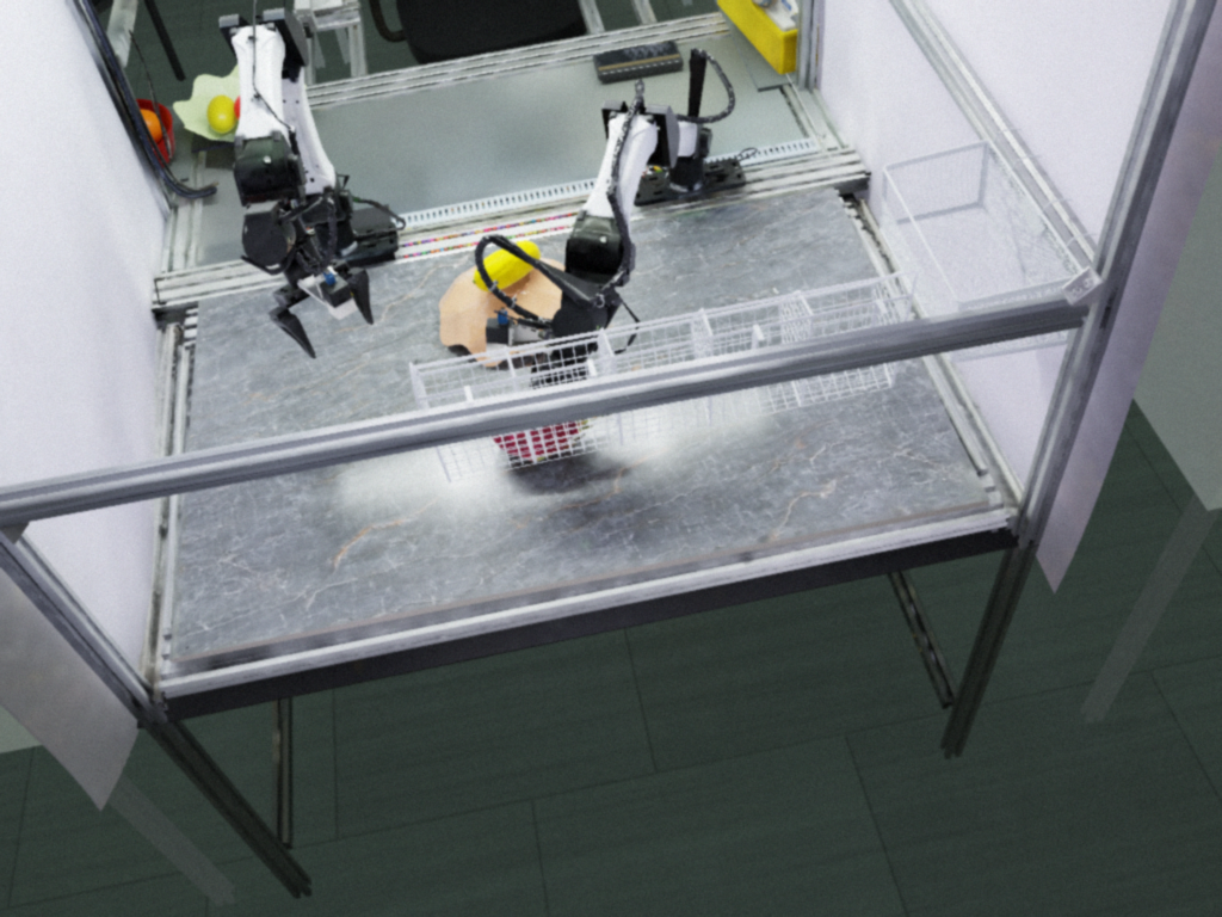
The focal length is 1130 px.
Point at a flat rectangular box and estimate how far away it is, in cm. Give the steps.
Location: (648, 61)
Edge pixels: (595, 67), (679, 53)
Size in pixels = sqrt((679 - 595)^2 + (67 - 53)^2) = 85 px
Real size: about 16.9 cm
Distance = focal length * real size / size in pixels = 1130 * 16.9 / 85 = 224.7 cm
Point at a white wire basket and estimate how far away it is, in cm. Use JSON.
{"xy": [1029, 205], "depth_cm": 132.3}
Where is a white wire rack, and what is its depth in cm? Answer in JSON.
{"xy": [418, 381], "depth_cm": 127.8}
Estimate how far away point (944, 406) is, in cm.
165.2
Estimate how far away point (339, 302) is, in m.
1.51
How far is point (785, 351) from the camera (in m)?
1.19
